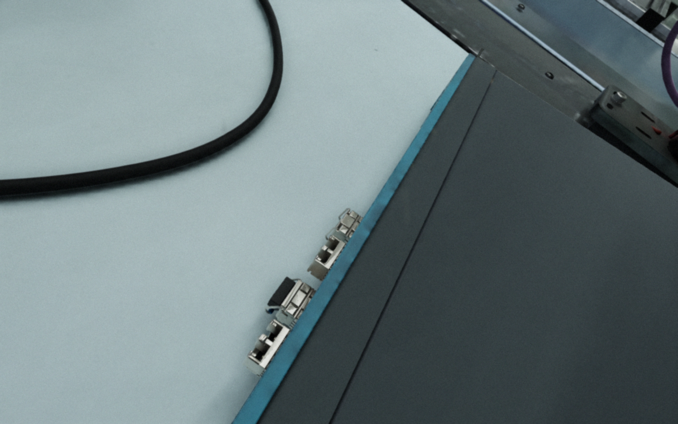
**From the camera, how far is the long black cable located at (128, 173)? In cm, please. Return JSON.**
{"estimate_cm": 15.8}

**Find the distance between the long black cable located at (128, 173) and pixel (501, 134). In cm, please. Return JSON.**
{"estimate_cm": 18.1}

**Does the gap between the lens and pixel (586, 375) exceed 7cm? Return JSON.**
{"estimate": true}

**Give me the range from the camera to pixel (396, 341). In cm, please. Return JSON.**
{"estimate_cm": 11.6}

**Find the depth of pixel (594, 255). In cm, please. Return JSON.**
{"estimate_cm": 17.4}

